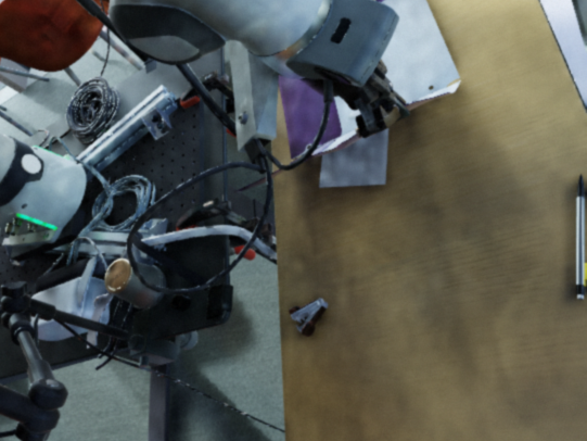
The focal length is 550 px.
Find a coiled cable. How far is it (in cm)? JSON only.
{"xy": [75, 111], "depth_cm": 123.9}
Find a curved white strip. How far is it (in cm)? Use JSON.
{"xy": [193, 231], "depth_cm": 84.0}
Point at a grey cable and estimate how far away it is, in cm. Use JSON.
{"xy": [142, 202], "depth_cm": 95.5}
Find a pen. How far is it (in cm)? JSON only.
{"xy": [581, 276], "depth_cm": 59.6}
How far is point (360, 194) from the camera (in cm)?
82.2
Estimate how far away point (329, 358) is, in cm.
74.4
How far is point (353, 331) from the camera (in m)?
0.740
